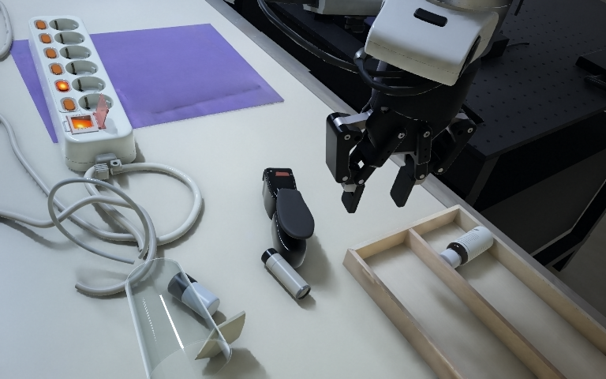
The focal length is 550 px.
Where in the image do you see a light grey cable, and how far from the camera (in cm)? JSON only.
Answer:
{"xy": [16, 148], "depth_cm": 62.7}

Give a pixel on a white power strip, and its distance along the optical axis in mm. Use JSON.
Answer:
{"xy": [69, 62], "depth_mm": 718}

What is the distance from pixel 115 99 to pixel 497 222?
2.660ft

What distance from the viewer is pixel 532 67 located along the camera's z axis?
1019 millimetres

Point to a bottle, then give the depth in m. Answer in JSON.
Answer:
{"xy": [475, 241], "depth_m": 0.612}

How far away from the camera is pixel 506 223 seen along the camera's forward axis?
1193mm

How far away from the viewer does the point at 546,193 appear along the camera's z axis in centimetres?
124.3

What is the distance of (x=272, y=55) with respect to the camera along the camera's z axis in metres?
0.93

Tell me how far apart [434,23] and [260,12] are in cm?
78.1

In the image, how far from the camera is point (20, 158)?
616 millimetres

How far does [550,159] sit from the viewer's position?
48.54 inches

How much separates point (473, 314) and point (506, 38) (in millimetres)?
630

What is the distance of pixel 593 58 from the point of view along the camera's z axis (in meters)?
1.06

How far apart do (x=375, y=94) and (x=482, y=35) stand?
0.10 m

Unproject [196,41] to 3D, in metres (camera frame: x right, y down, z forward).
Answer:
(-0.177, -0.245, 0.913)

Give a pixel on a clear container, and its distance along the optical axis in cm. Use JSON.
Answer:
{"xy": [166, 300], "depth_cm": 43.8}

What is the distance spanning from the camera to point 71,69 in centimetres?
72.6

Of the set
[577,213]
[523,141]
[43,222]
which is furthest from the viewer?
[577,213]

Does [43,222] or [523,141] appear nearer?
[43,222]

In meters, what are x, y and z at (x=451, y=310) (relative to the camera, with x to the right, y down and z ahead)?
(0.153, 0.125, 0.567)

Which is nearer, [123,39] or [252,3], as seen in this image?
[123,39]
